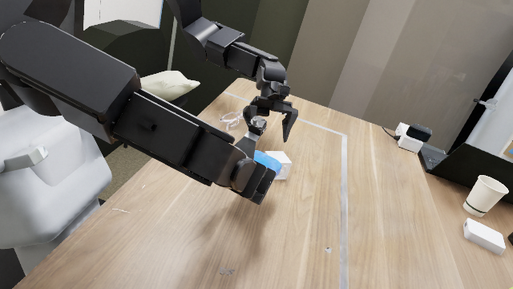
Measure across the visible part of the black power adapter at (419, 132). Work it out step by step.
Physical size ≈ 8.0 cm
Opposite edges: (408, 128), (430, 136)
Size in pixels = sqrt((430 - 408)^2 + (136 - 128)^2) = 23 px
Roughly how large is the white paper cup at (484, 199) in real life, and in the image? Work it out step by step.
Physical size ≈ 13.1 cm
Opposite edges: (476, 216), (495, 179)
Size in pixels = sqrt((495 - 476)^2 + (216 - 179)^2) = 42 px
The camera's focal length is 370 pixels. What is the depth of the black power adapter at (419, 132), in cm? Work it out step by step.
Depth = focal length * physical size / size in pixels = 370 * 8.0 / 23 = 128.7 cm
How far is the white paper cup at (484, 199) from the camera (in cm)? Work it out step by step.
Depth = focal length * physical size / size in pixels = 370 * 13.1 / 42 = 115.4 cm
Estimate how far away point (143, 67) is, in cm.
234.8
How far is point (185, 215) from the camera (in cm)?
73.3
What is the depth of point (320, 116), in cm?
138.9
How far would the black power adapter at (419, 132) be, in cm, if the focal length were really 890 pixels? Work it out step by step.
Depth = focal length * physical size / size in pixels = 890 * 8.0 / 23 = 309.6 cm
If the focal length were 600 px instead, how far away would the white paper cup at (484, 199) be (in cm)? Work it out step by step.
Depth = focal length * physical size / size in pixels = 600 * 13.1 / 42 = 187.1 cm
